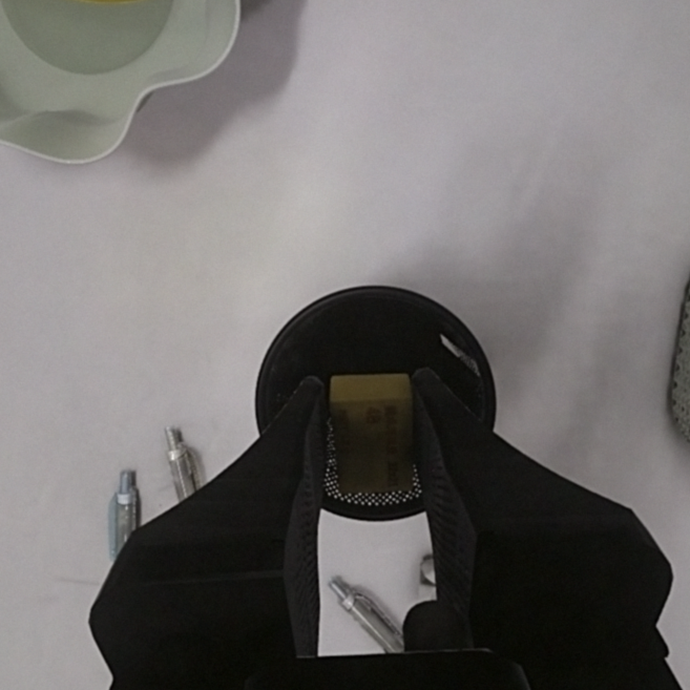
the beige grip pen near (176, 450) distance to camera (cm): 25.7
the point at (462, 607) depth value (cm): 6.6
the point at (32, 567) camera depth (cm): 28.7
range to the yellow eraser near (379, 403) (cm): 10.9
